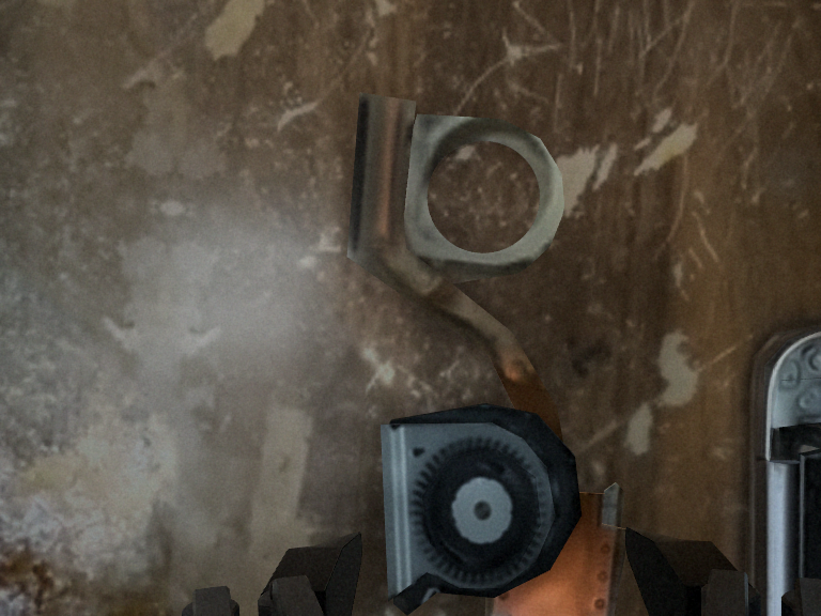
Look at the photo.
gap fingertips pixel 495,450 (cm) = 3
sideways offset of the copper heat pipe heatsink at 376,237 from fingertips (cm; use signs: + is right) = -3
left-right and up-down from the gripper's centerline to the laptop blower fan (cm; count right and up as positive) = [-1, +0]
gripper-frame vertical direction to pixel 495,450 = up
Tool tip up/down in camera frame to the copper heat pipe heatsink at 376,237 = up
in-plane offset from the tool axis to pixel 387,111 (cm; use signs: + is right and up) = [-3, +11]
